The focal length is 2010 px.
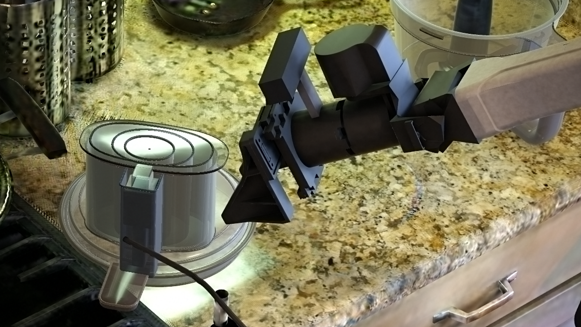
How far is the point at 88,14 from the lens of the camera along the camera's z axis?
2.391m

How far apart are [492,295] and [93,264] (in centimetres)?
48.2

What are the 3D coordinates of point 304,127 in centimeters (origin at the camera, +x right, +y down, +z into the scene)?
(1.4, -3.5, 194.1)

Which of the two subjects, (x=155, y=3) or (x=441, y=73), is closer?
(x=441, y=73)

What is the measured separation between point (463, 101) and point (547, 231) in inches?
18.96

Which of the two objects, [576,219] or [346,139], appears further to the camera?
[576,219]

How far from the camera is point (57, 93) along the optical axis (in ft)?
7.613

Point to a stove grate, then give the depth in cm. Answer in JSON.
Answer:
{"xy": [91, 281], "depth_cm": 204.8}

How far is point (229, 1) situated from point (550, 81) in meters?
0.763

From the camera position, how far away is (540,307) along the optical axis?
7.774 ft

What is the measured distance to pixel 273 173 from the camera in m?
1.933

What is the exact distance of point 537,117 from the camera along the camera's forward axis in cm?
183.5

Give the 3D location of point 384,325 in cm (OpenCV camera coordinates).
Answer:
(10.1, 17.4, 215.3)

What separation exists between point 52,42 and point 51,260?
272mm

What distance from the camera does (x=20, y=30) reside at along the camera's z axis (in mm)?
2161

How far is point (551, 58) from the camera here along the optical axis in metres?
1.807

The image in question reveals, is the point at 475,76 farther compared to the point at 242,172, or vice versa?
the point at 242,172

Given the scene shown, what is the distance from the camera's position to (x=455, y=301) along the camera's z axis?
2.227 meters

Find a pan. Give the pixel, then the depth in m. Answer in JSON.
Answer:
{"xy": [45, 139], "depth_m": 2.045}
